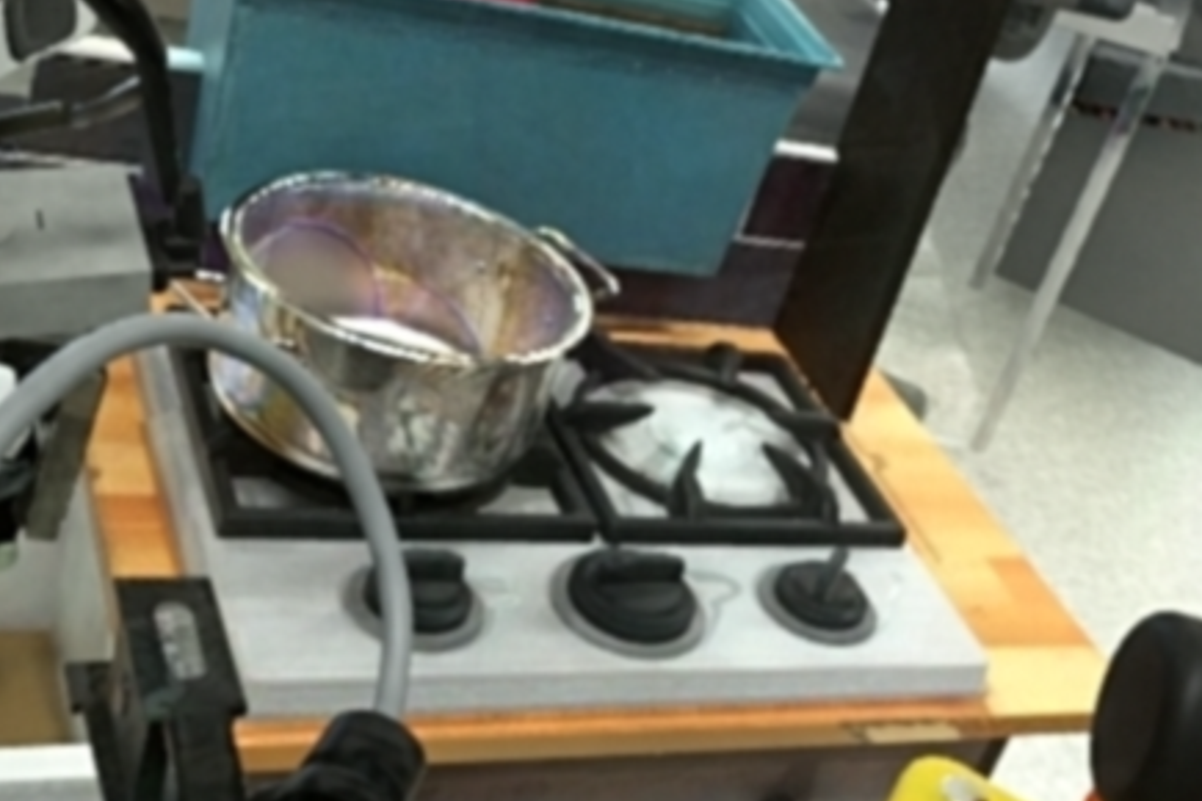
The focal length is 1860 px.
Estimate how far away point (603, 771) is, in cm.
66.9
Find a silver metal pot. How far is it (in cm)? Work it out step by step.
Location: (421, 277)
Edge pixels: (254, 185), (541, 419)
Apparent size = √((541 - 254)² + (419 - 185)²) = 370 px
True size ≈ 13.3 cm
Distance from the camera = focal length × true size / apparent size = 1860 × 13.3 / 370 = 66.9 cm
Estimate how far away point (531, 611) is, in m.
0.65
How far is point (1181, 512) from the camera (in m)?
2.20
